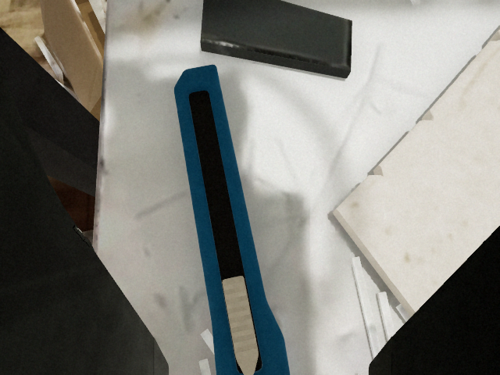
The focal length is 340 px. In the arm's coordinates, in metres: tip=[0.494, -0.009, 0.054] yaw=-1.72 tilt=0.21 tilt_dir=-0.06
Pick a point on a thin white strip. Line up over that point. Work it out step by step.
Thin white strip: at (382, 302)
Where the gripper would land: (264, 332)
Error right in the picture ≈ 0.047 m
Error up in the picture ≈ 0.009 m
Picture right, in the arm's axes = (cos(yaw), sin(yaw)) = (cos(-1.72), sin(-1.72)) = (-0.149, -0.989)
Picture up, in the arm's axes = (-sin(yaw), cos(yaw)) = (0.989, -0.149)
Move = error right * picture right + error up * picture up = 0.047 * (-0.149, -0.989) + 0.009 * (0.989, -0.149) = (0.002, -0.048) m
New position = tip + move = (0.494, -0.009) + (0.002, -0.048) = (0.496, -0.057) m
Length of the move = sqrt(0.002^2 + (-0.048)^2) = 0.048 m
Lined up before moving (within 0.02 m)? 0.048 >= 0.02, so no
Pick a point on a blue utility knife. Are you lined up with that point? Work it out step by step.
Blue utility knife: at (210, 161)
Where the gripper would land: (264, 332)
Error right in the picture ≈ -0.022 m
Error up in the picture ≈ 0.064 m
Picture right, in the arm's axes = (cos(yaw), sin(yaw)) = (cos(-1.72), sin(-1.72)) = (-0.149, -0.989)
Picture up, in the arm's axes = (-sin(yaw), cos(yaw)) = (0.989, -0.149)
Move = error right * picture right + error up * picture up = -0.022 * (-0.149, -0.989) + 0.064 * (0.989, -0.149) = (0.067, 0.012) m
New position = tip + move = (0.494, -0.009) + (0.067, 0.012) = (0.561, 0.003) m
Length of the move = sqrt(0.067^2 + 0.012^2) = 0.068 m
Lined up (within 0.02 m)? 0.068 >= 0.02, so no
